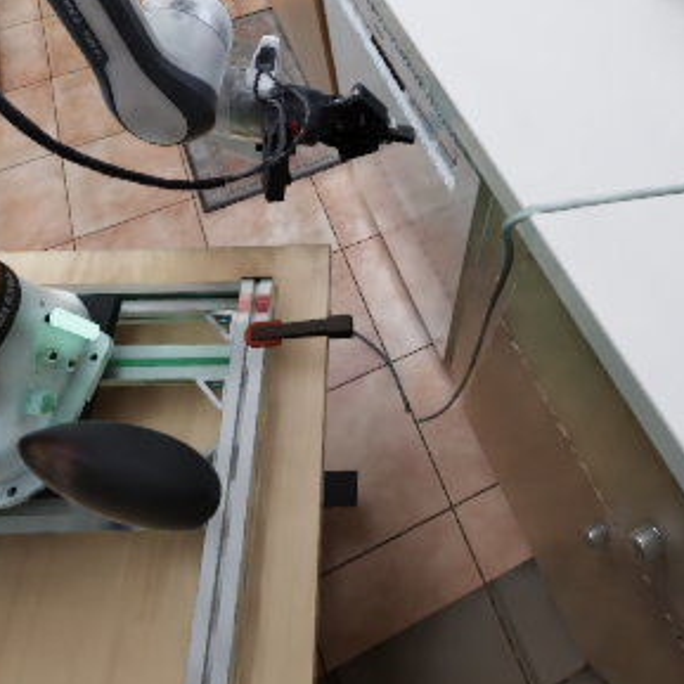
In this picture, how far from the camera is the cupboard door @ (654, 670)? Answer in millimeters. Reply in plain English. Somewhere near 687 mm.
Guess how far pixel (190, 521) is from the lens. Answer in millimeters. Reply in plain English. Roughly 548 mm from the viewpoint.
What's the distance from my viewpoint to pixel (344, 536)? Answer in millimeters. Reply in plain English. 1310 mm from the camera.
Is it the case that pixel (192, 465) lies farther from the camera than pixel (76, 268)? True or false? False.
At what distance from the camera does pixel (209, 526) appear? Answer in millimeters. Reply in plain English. Depth: 562 mm.
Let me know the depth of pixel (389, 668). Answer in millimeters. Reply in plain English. Maybe 1254 mm.
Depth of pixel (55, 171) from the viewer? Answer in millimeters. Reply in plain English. Roughly 1716 mm from the viewpoint.
